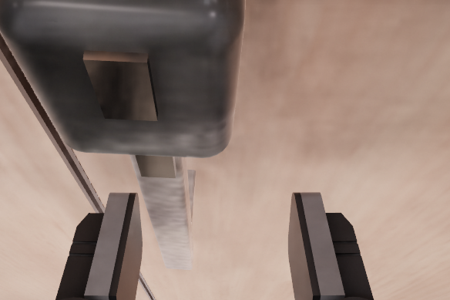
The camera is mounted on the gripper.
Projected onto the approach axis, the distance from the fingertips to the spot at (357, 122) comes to 7 millimetres.
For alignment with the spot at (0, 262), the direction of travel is left.
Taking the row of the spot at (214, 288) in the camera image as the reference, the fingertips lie above it.
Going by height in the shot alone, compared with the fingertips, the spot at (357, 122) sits higher.
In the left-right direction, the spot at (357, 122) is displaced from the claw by 34 millimetres to the right.
